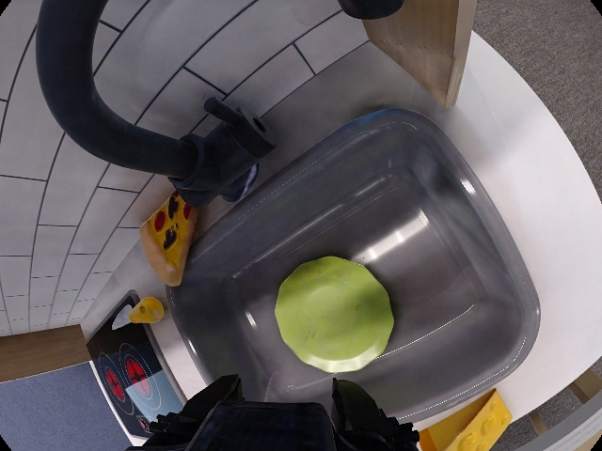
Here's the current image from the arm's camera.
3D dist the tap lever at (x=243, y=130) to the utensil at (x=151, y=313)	17.2cm
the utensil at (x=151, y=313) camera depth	18.3cm
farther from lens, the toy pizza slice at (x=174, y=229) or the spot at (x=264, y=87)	the toy pizza slice at (x=174, y=229)
